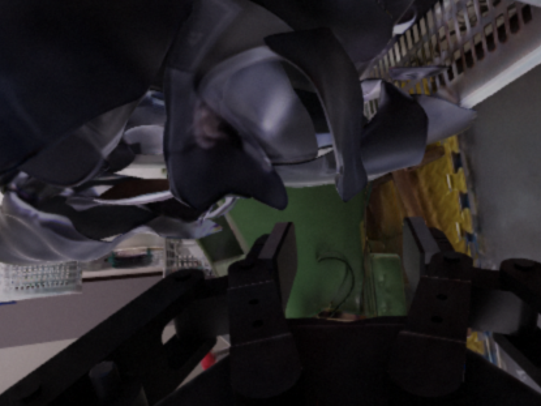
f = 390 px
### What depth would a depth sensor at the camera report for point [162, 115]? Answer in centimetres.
39.2

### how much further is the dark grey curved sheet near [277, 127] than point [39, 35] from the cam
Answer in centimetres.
8.8

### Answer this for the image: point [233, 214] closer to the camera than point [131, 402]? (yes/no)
No

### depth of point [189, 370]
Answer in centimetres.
11.3

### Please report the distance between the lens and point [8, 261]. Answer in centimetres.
46.1

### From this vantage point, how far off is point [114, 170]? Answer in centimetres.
44.5

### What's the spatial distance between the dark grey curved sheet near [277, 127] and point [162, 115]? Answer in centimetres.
13.5

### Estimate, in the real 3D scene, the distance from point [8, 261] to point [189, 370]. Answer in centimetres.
43.3

